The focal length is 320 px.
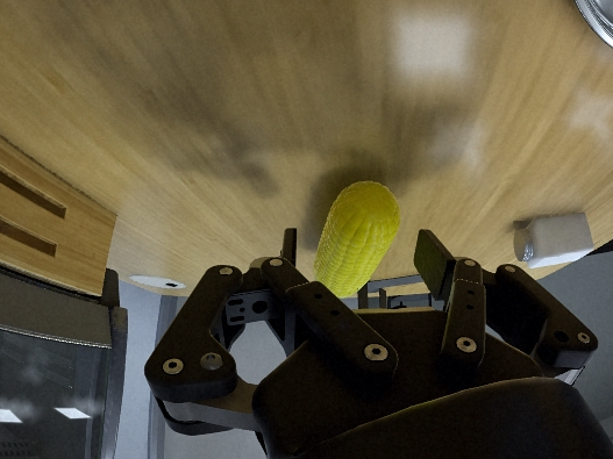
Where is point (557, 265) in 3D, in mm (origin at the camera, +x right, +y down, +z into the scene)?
(385, 60, 374)

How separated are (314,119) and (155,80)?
2.45 inches

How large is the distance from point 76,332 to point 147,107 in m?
0.148

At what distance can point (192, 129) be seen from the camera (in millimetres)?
122

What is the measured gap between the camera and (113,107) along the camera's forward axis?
4.10 inches

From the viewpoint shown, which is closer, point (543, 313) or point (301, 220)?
point (543, 313)

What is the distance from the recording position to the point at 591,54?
0.223 feet

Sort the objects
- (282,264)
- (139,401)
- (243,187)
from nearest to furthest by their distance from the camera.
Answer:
1. (282,264)
2. (243,187)
3. (139,401)

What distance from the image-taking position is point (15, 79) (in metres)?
0.078

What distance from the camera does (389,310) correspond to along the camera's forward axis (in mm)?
99

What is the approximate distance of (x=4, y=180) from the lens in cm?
15.1

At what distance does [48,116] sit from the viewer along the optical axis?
10.2 cm

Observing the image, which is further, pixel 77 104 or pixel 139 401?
pixel 139 401

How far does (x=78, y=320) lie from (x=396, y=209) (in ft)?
0.657

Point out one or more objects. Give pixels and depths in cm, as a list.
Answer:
- wooden slatted stand (77, 239): 16.5 cm
- yellow corn (364, 223): 14.0 cm

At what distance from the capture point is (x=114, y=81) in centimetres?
9.1

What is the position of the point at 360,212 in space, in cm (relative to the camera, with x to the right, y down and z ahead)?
(2.4, -0.8, 14.0)

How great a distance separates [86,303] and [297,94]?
0.188 m
